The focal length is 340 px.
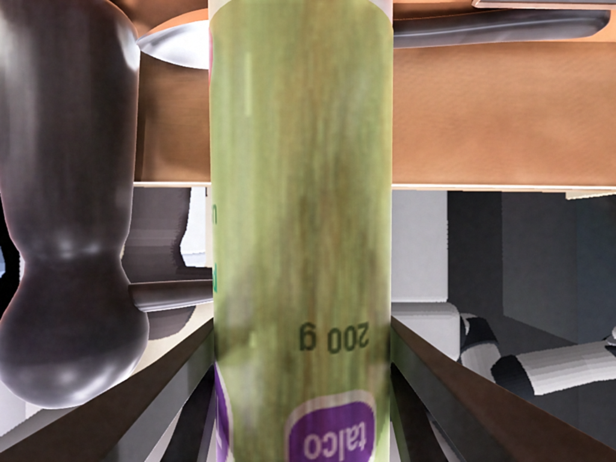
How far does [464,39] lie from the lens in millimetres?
136

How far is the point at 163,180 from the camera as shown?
0.160 metres

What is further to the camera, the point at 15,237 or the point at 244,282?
the point at 15,237

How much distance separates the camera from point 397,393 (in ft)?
0.312

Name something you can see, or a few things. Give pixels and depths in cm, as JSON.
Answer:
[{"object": "spoon", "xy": [526, 30], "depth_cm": 13.2}]

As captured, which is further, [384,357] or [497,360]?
[497,360]

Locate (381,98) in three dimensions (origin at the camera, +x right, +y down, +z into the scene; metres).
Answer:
(0.018, -0.033, 0.085)

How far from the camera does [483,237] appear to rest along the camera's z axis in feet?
0.581

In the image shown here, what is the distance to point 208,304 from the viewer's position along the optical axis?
17.4 cm

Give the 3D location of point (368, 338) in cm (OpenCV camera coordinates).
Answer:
(1.5, 2.7, 8.5)

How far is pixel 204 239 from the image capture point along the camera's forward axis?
173 millimetres

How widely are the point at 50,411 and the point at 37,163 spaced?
13.8 cm

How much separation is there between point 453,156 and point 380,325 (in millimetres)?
108

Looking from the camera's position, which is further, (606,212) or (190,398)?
(606,212)

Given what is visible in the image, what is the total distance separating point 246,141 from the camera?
0.079 m

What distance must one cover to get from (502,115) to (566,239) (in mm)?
76

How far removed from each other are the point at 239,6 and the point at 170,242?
0.124 meters

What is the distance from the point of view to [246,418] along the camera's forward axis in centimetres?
8.4
